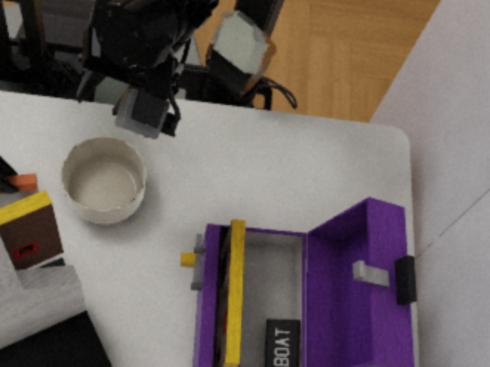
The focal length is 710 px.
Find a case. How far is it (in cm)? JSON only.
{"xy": [345, 308], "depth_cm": 85.6}
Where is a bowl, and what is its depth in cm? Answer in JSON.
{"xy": [102, 162], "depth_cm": 99.2}
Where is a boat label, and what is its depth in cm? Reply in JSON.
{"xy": [283, 347], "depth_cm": 83.8}
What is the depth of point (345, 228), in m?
0.859
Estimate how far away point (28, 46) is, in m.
1.055
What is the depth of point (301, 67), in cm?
198.6
